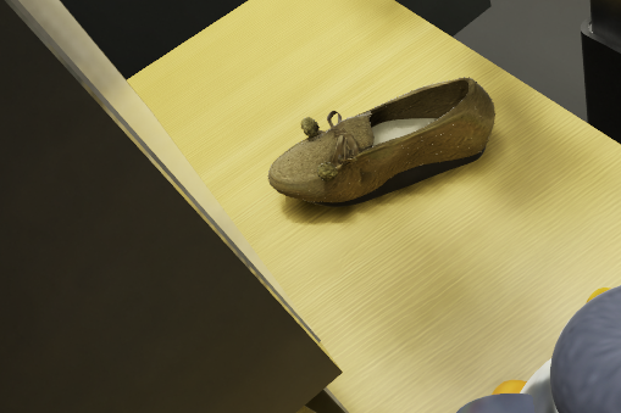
From the image, the width of the brown shoe at pixel x=464, y=115 is estimated at 8.9 cm.
Measured along its longest side, the brown shoe at pixel x=464, y=115 is about 23.9 cm.
